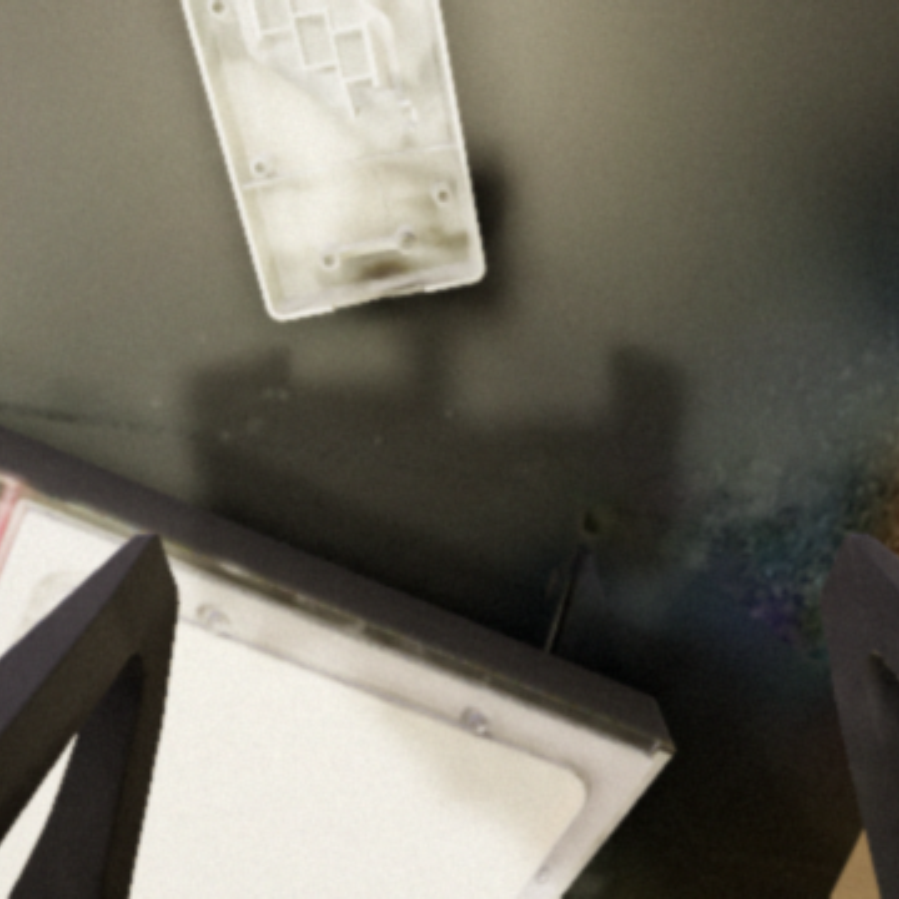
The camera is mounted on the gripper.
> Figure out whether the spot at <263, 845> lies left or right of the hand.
Left, I think.
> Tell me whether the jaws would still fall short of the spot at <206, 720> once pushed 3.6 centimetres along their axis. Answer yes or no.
yes
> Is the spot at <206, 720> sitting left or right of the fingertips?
Left!
